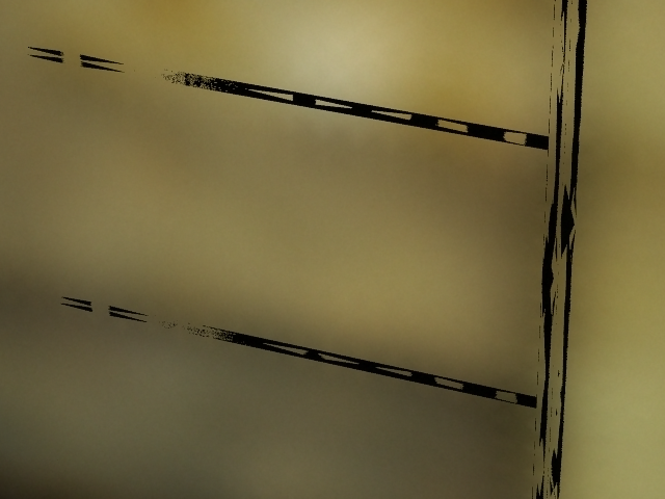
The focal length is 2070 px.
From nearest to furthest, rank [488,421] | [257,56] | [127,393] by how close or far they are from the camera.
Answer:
[257,56], [488,421], [127,393]

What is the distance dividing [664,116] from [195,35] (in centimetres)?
42.0

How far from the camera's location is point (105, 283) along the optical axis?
204.7 centimetres

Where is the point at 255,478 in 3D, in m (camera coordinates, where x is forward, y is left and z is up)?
(2.132, 0.080, -0.235)

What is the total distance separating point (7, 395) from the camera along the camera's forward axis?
2.192 m

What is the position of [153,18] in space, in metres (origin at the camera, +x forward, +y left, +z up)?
(1.838, 0.159, 0.205)

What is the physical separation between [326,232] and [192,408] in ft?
0.973

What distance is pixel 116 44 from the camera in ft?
6.132

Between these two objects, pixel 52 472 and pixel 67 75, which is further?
pixel 52 472

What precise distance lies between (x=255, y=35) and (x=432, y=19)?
16.9cm

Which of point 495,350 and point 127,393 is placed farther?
point 127,393

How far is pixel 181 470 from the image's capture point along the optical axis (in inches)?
85.20

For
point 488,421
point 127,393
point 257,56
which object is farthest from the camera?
point 127,393

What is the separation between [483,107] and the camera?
176.9cm

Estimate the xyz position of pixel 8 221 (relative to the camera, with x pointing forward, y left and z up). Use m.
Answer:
(2.045, 0.319, 0.027)

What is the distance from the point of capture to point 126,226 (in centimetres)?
199.3

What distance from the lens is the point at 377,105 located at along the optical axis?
180.7 centimetres

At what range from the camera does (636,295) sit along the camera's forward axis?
1.827 meters

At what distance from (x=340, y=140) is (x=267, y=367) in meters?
0.295

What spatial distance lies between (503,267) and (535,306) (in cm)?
4.8

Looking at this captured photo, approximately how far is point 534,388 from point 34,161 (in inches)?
20.55

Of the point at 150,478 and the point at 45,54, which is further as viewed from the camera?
the point at 150,478

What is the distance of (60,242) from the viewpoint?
2036 millimetres
